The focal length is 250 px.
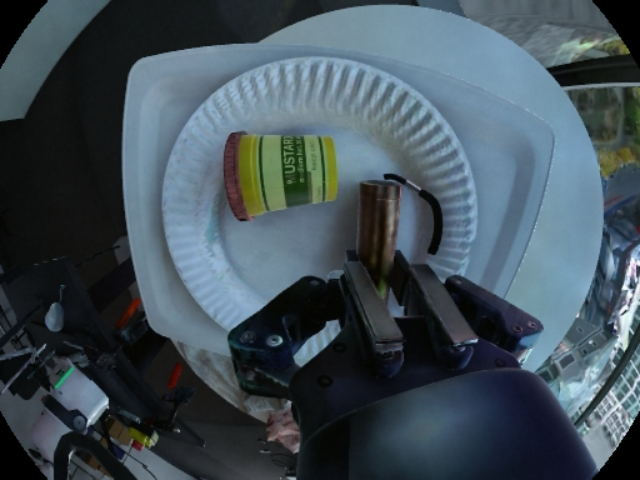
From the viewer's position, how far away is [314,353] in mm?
198

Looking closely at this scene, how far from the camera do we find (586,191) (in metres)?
0.28

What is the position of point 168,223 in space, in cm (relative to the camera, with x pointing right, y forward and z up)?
(-10.9, 15.7, 1.2)

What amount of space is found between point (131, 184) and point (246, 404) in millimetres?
490

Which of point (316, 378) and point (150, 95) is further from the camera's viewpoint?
point (150, 95)

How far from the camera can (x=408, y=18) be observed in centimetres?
22.1

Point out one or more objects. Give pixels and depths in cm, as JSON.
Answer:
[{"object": "small yellow tub", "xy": [298, 164], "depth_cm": 11.6}, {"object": "small bronze torch", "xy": [379, 248], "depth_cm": 14.4}]

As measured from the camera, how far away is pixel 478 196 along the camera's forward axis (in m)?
0.15

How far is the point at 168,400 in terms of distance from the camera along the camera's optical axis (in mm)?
434

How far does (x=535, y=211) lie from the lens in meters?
0.15

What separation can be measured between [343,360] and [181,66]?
19.9cm

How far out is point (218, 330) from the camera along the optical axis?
212 millimetres

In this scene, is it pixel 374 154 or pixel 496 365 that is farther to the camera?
pixel 374 154

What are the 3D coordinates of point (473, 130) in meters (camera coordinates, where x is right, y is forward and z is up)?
(0.105, 0.138, 0.075)

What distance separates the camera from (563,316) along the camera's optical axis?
0.38 m

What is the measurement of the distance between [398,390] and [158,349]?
70.7 centimetres

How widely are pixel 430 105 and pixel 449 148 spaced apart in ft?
0.09

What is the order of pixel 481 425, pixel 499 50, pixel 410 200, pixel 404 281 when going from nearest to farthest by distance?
pixel 481 425 < pixel 404 281 < pixel 410 200 < pixel 499 50
